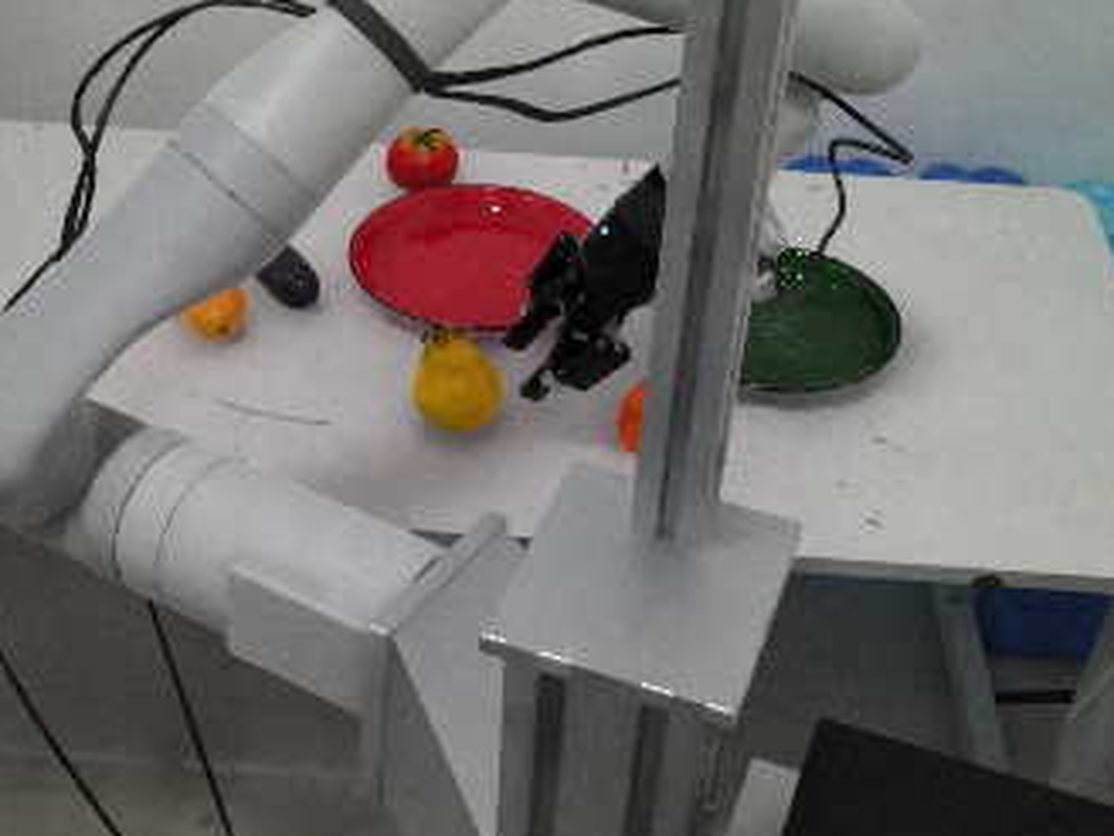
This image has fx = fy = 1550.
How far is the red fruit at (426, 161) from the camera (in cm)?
157.1
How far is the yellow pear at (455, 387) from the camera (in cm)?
129.4
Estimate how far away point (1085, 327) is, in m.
1.48
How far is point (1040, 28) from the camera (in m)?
1.81
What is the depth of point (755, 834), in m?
0.85
